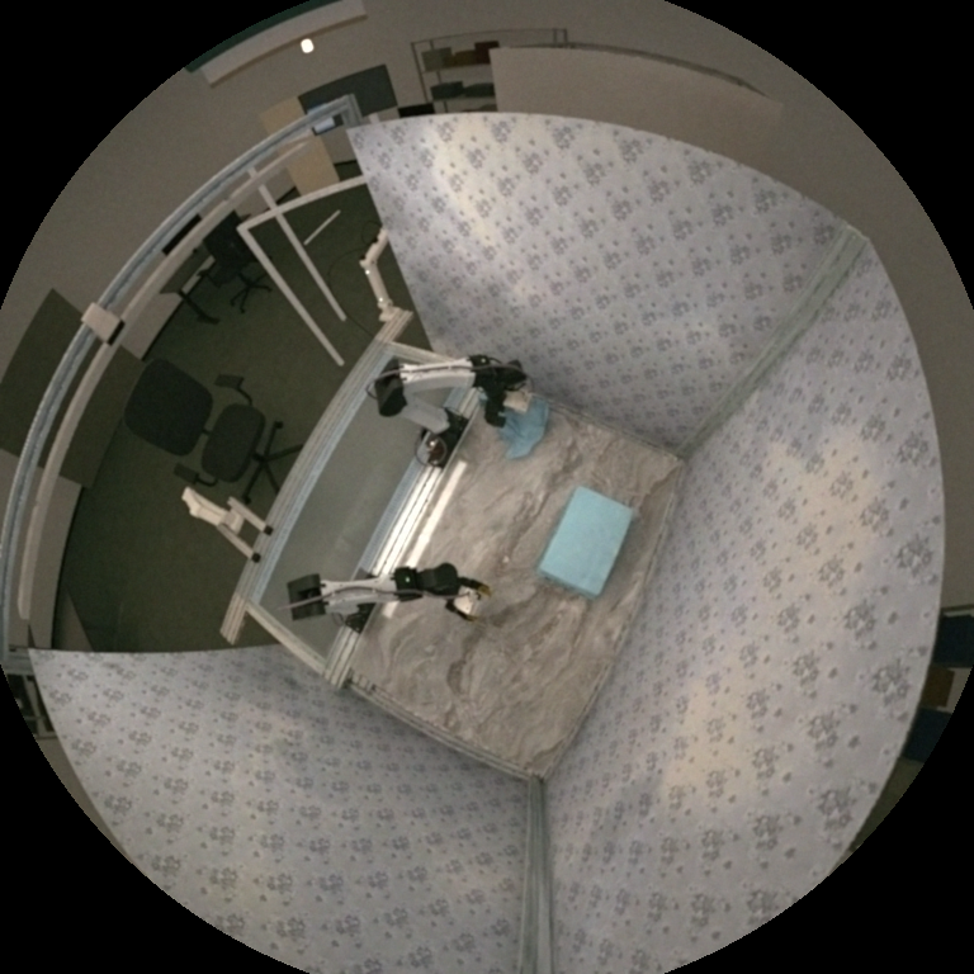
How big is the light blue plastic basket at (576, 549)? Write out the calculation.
Actual size ≈ 29.3 cm
Edges: (564, 587), (606, 497)
Apparent size = √((606 − 564)² + (587 − 497)²) = 99 px
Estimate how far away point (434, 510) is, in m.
1.139
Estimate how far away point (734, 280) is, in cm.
48.9
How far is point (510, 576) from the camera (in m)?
1.050
